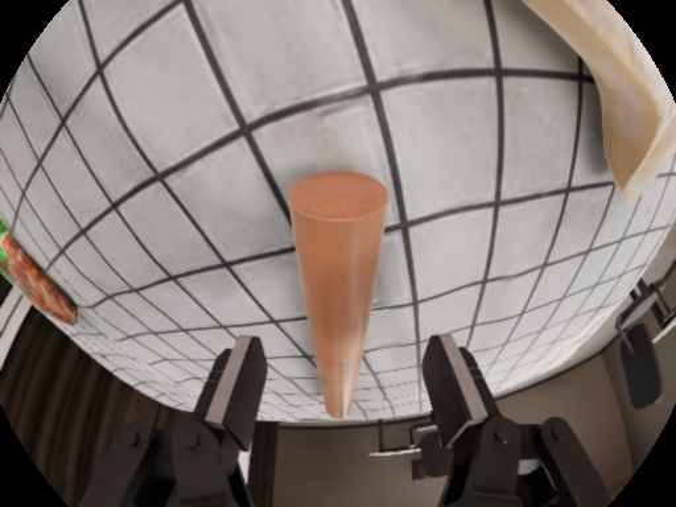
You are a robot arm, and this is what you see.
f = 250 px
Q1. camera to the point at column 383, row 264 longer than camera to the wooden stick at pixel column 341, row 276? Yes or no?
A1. yes

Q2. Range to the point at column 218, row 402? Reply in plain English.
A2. About 57mm from the camera.

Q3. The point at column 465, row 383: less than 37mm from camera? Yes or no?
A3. no

